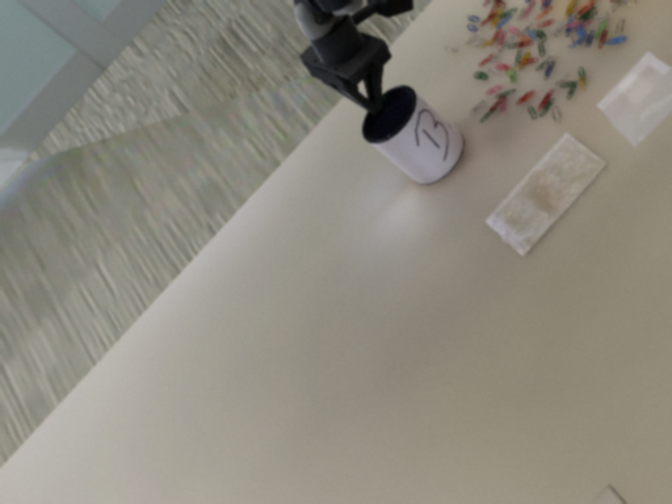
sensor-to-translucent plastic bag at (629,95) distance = 2.6 m
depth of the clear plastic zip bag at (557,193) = 2.7 m
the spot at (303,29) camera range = 2.7 m
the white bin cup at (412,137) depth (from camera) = 2.8 m
